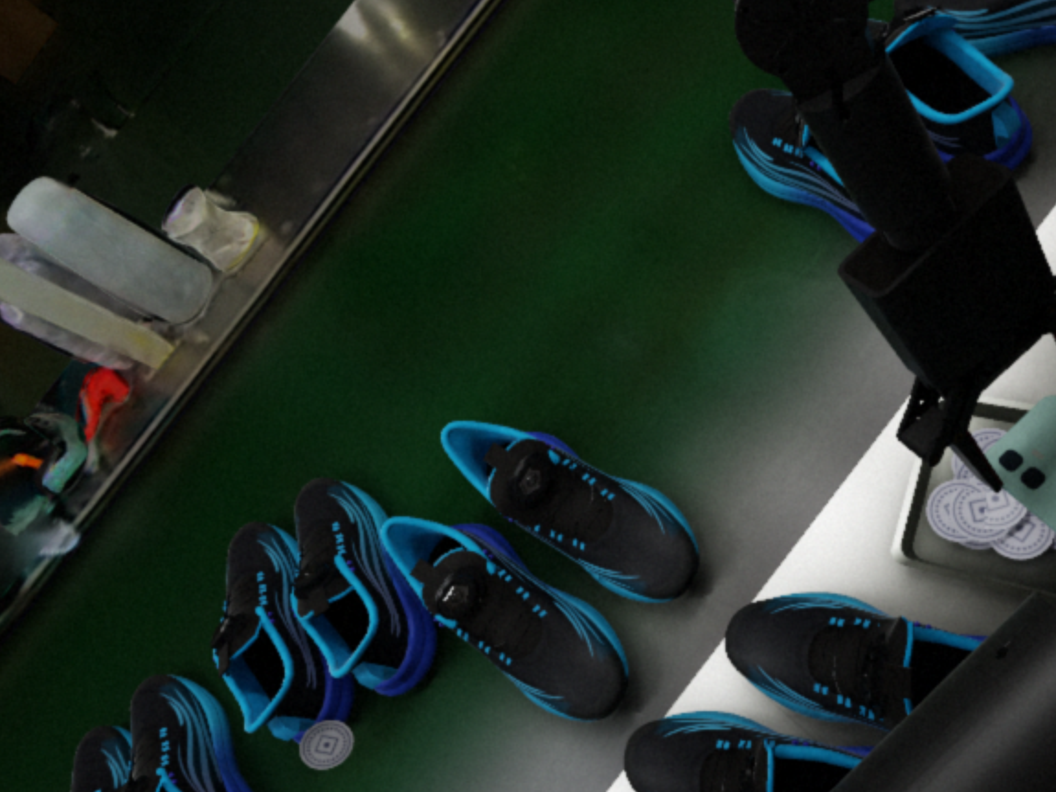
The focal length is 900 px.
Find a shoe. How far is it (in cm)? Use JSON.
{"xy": [509, 610], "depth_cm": 81.3}
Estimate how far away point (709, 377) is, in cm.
90.1
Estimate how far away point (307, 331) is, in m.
1.158
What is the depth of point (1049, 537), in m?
0.713
